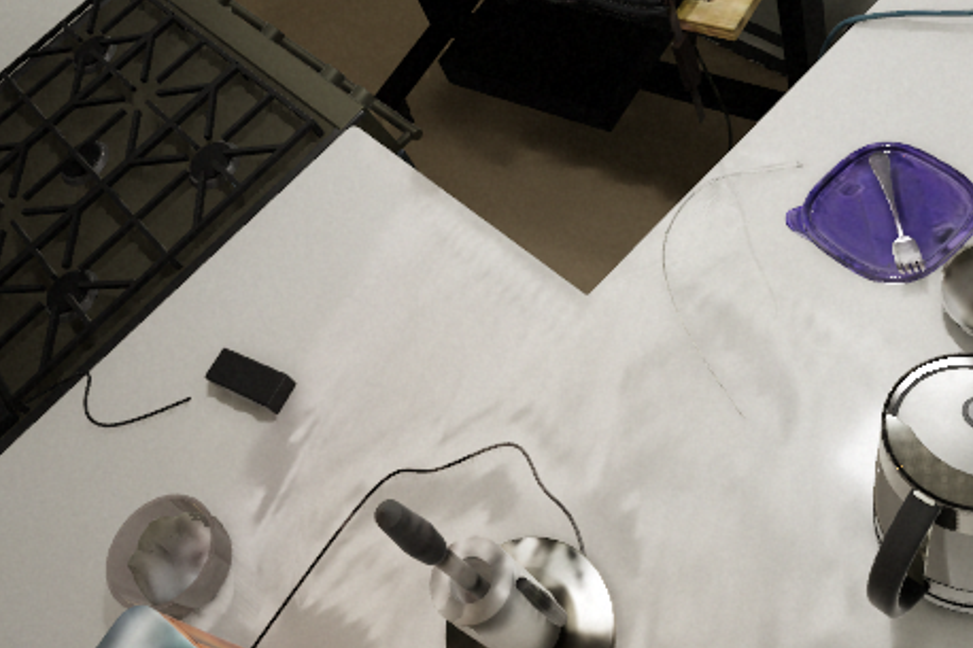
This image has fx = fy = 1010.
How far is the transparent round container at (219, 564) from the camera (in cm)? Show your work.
True span ~ 14.1 cm
Edge pixels: (127, 519), (209, 601)
Span in pixels = sqrt((209 - 127)**2 + (601 - 519)**2) = 116 px
Distance from the camera = focal length * true span / span in pixels = 1010 * 14.1 / 116 = 122.8 cm
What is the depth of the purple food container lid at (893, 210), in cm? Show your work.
True span ~ 17.2 cm
Edge pixels: (841, 263), (943, 161)
Span in pixels = sqrt((943 - 841)**2 + (263 - 161)**2) = 144 px
Distance from the camera = focal length * true span / span in pixels = 1010 * 17.2 / 144 = 120.6 cm
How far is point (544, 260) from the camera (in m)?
2.405
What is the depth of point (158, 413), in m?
1.348
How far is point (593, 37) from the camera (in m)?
2.445
